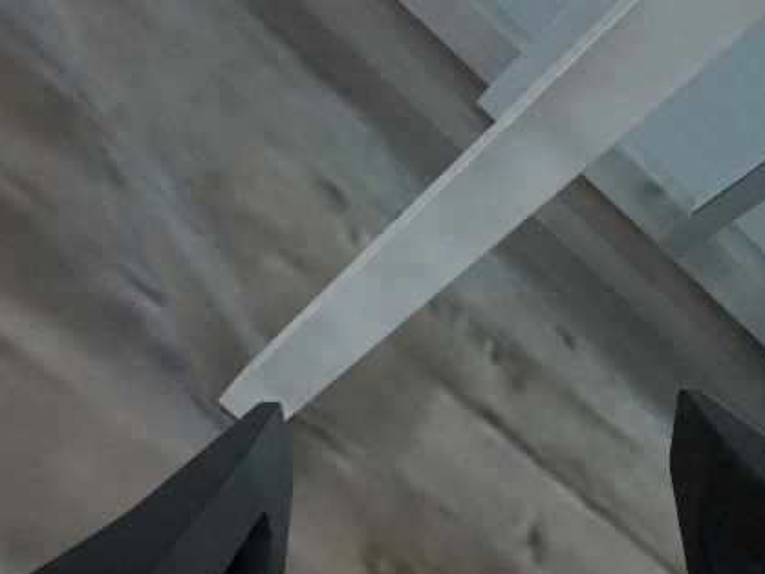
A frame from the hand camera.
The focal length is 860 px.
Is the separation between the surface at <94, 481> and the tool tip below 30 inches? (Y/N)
Y.

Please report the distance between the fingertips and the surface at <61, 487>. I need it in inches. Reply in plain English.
The surface at <61, 487> sits 17.4 inches from the gripper's fingertips.

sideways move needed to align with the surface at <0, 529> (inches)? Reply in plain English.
To line the gripper up with the surface at <0, 529>, it needs to move 9.7 inches left.

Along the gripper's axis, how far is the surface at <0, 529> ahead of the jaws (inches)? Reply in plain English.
The axial distance from the jaws to the surface at <0, 529> is 8.9 inches.

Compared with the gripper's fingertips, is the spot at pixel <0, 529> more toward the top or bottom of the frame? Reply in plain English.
The spot at pixel <0, 529> is closer to the bottom edge than the gripper's fingertips.

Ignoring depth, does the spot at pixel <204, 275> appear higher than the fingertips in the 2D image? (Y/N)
Y.

